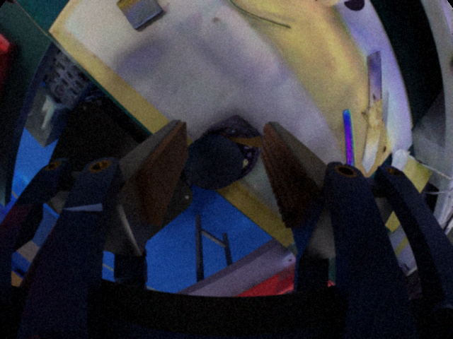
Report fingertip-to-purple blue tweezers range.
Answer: 5.1 inches
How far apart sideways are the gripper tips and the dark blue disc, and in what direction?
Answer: left: 0.1 inches
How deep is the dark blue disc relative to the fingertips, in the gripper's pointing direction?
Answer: 1.0 inches
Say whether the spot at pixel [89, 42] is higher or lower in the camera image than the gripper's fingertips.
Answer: higher
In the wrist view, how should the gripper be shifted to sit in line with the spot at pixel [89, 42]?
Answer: left: 3.8 inches and up: 2.8 inches
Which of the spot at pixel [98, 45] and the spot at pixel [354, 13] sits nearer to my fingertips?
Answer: the spot at pixel [98, 45]
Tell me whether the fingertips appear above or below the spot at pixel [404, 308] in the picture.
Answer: above
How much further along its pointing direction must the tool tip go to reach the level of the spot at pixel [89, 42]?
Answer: 1.1 inches
